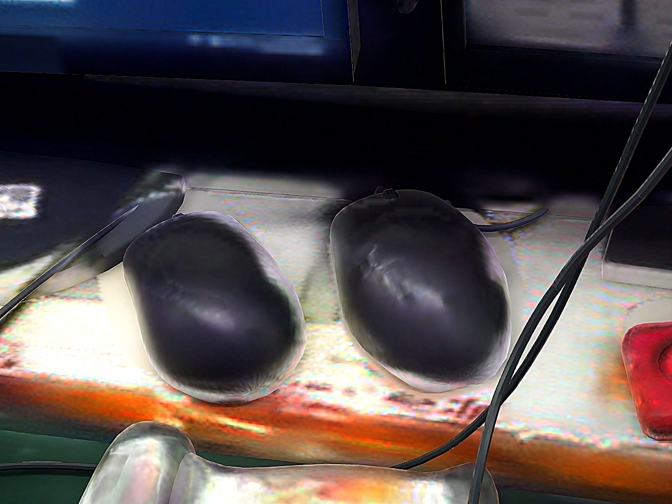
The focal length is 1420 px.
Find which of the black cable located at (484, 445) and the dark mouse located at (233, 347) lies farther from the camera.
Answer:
The dark mouse.
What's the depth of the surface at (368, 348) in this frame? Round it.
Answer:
~0.54 m.
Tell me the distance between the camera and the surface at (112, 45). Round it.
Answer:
~0.57 m.
